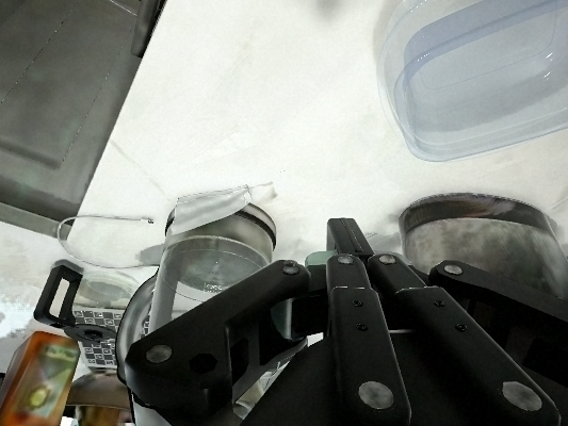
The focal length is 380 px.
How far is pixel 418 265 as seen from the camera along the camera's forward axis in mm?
443

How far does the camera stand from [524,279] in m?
0.41

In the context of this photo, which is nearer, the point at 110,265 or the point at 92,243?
the point at 92,243

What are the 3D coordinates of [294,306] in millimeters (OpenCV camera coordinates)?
(3, 27, 112)

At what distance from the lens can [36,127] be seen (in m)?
0.67

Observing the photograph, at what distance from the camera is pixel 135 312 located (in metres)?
0.50

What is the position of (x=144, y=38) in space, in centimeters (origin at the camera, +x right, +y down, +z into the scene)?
(-16.0, -20.0, 43.2)

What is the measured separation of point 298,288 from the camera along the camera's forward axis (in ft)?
0.36

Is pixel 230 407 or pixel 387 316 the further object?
pixel 387 316

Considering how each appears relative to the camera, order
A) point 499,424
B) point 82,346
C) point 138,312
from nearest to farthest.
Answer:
point 499,424 < point 138,312 < point 82,346

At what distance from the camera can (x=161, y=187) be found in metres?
0.48

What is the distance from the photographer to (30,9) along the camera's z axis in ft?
2.62

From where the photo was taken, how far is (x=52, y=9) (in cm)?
83.6

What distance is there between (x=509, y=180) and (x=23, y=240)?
0.68m

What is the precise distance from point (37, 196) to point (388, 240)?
1.835ft

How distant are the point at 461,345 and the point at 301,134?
348mm

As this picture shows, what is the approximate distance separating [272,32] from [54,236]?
0.46m
